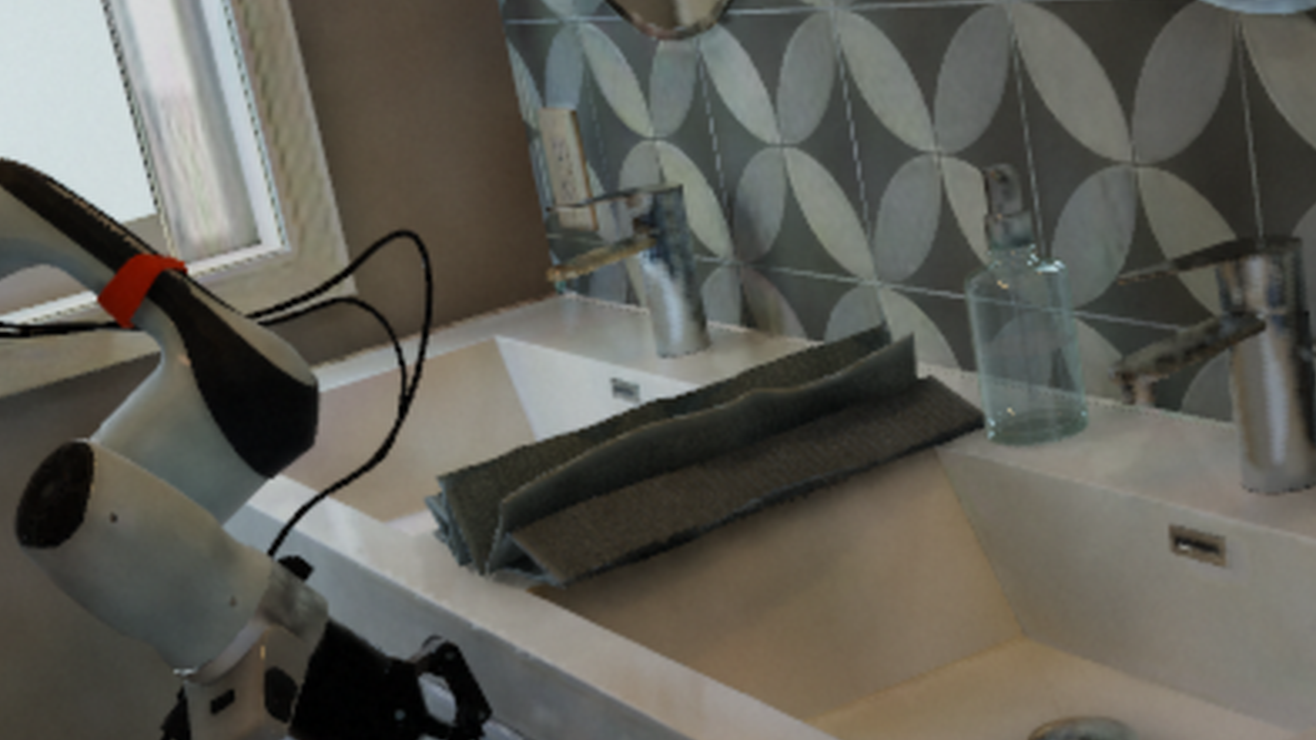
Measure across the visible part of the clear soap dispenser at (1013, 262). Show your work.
Real span ≈ 19.3 cm
Endpoints: (1000, 164), (1039, 444)
Span in the image = √((1039 − 1000)² + (444 − 164)²) = 283 px
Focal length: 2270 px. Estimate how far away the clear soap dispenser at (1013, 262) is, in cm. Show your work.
Distance from the camera = focal length × real span / span in the image = 2270 × 19.3 / 283 = 154.8 cm
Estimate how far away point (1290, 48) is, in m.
1.360
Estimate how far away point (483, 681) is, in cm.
147.7
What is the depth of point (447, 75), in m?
2.316
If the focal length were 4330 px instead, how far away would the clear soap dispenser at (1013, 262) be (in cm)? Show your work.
Distance from the camera = focal length × real span / span in the image = 4330 × 19.3 / 283 = 295.3 cm
